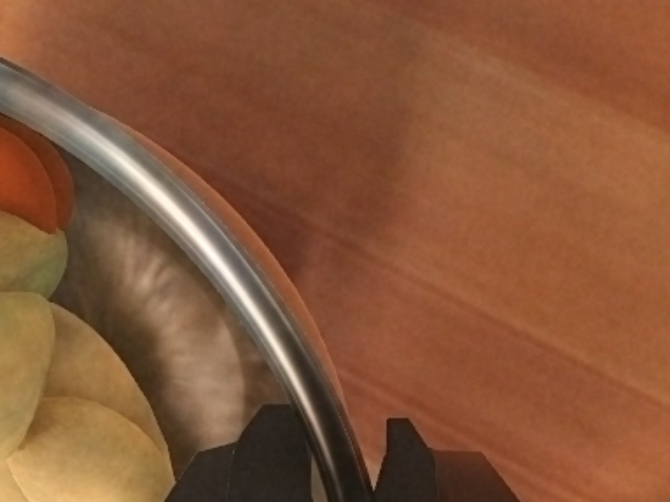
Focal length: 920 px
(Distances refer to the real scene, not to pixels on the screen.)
The Euclidean distance from pixel 132,240 to pixel 49,427 measures 2.5 cm.
Between pixel 508,415 and pixel 49,427, the greater distance from the camera belongs to pixel 508,415.
The distance from the camera to pixel 88,296 is 11.7 cm.
In the real scene, pixel 462,445 and pixel 88,296 are separated by 5.3 cm, point to point.
Between pixel 42,471 and pixel 462,445, the one that lies farther from the camera is pixel 462,445.
Pixel 132,240 is at a depth of 11.1 cm.
The distance from the camera to pixel 203,431 comes out to 11.9 cm.
